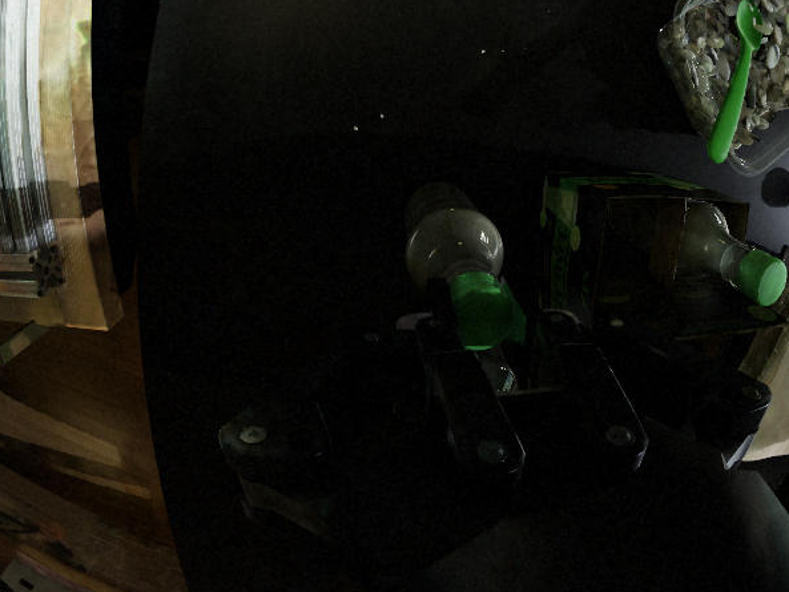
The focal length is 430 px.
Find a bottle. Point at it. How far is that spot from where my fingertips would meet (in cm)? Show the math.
Where the fingertips would meet: pixel (471, 298), depth: about 17.0 cm
Bottle: pixel (446, 230), depth: about 19.9 cm
Ahead = object depth - fingertip depth = 19.9 - 17.0 = 2.9 cm
Right of the fingertips: about -0.6 cm
Down from the fingertips: about -2.9 cm
Straight-line distance = sqrt(ahead^2 + right^2 + down^2) = sqrt(2.9^2 + (-0.6)^2 + (-2.9)^2) = 4.1 cm
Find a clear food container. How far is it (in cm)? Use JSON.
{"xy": [777, 133], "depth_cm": 22.9}
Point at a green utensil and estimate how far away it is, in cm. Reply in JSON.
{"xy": [733, 97], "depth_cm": 21.0}
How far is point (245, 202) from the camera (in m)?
0.322
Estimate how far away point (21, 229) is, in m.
0.247
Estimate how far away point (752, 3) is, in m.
0.205
